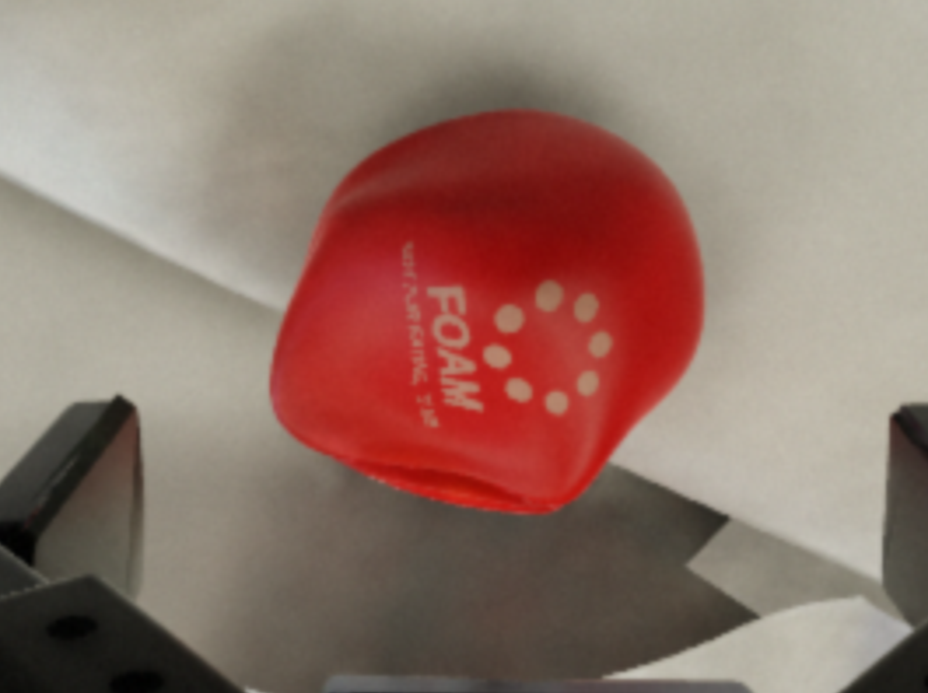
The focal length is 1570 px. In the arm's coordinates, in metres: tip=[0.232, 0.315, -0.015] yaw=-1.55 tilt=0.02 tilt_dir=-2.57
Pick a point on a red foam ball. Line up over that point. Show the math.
Red foam ball: pixel (435, 376)
Spot straight below the gripper: (506, 391)
Offset right in the image ≈ -0.009 m
Offset up in the image ≈ 0.001 m
Image right, in the arm's axes = (cos(yaw), sin(yaw)) = (cos(-1.55), sin(-1.55)) = (0.021, -1.000)
Image up, in the arm's axes = (-sin(yaw), cos(yaw)) = (1.000, 0.021)
Move = offset right × image right + offset up × image up = -0.009 × (0.021, -1.000) + 0.001 × (1.000, 0.021) = (0.001, 0.009) m
Target = tip + move = (0.232, 0.315) + (0.001, 0.009) = (0.233, 0.324) m
Distance to move = √(0.001² + 0.009²) = 0.009 m
Already lined up (within 0.02 m)? 0.009 < 0.02, so yes
